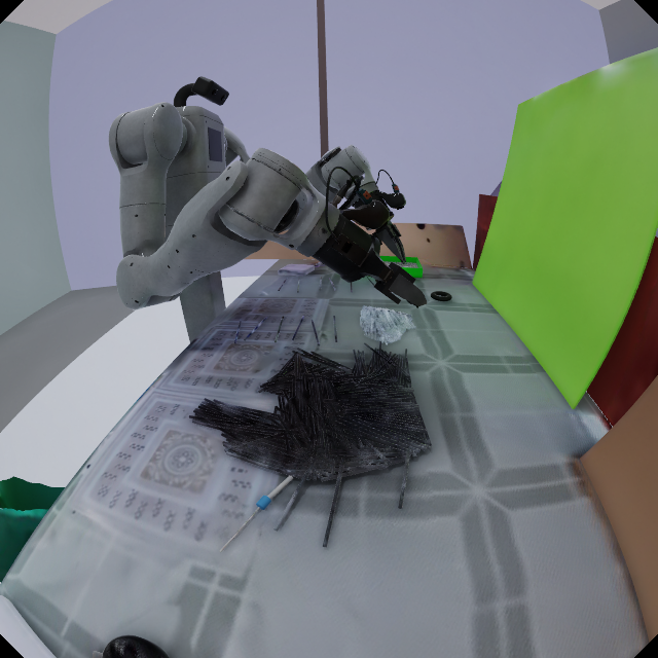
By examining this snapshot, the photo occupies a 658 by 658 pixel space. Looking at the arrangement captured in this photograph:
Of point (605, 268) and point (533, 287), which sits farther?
point (533, 287)

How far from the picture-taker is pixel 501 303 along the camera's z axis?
69.4cm

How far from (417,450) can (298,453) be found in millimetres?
138

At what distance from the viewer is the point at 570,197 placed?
433 millimetres

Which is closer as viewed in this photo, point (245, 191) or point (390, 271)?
point (245, 191)

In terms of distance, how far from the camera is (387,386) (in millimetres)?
424

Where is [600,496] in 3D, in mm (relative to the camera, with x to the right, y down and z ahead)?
(321, 197, 226)

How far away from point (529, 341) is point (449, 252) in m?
0.604

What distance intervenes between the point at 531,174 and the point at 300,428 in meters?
0.766

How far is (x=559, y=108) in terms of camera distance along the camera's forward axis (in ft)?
1.408

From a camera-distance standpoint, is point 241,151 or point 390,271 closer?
point 390,271

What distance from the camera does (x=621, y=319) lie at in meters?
0.296

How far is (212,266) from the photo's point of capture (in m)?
0.414

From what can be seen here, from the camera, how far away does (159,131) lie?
39.9 cm

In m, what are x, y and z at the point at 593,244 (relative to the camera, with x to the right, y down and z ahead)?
(0.440, -0.141, 0.368)

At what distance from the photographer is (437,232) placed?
1019 mm

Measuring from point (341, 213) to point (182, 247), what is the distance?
0.213m
